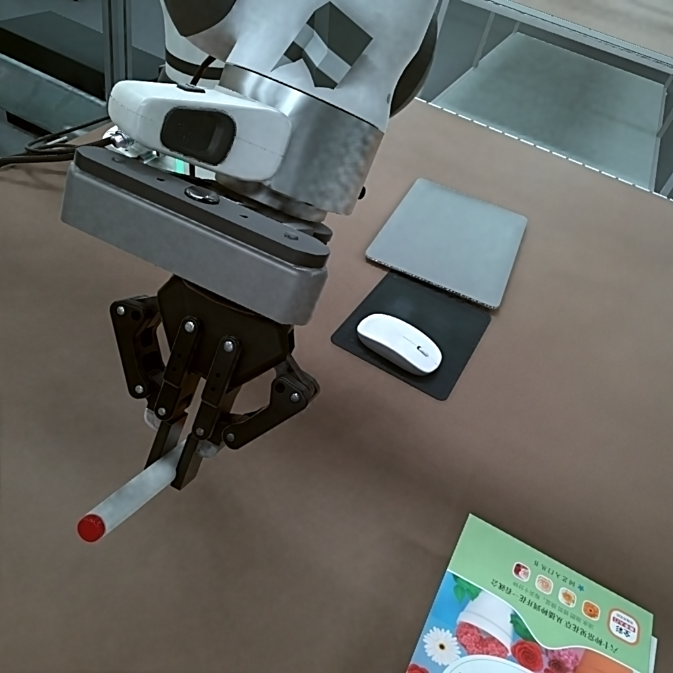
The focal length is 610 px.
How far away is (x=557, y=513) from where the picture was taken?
2.112 ft

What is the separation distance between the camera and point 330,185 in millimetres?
293

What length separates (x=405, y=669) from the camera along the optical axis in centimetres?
49.7

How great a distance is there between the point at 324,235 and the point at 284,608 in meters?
0.346

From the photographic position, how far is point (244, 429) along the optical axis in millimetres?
345

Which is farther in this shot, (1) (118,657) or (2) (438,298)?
(2) (438,298)

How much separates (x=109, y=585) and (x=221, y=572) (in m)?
0.090

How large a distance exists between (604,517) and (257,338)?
0.500 metres

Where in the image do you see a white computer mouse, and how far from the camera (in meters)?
(406, 349), 0.742 meters

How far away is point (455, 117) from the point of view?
1.398 meters

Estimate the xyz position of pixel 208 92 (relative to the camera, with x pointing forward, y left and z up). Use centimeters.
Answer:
(28.1, 6.0, 11.3)

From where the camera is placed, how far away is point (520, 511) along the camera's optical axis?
635mm

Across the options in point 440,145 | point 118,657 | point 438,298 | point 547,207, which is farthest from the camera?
point 440,145

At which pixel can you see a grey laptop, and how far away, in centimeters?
[423, 244], 94.7 centimeters

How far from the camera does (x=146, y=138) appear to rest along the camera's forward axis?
256 mm

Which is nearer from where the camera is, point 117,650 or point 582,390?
point 117,650

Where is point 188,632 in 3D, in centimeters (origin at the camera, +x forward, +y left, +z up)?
(48.2, 11.8, -23.6)

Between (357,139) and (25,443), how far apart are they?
45.8cm

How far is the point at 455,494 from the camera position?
0.634m
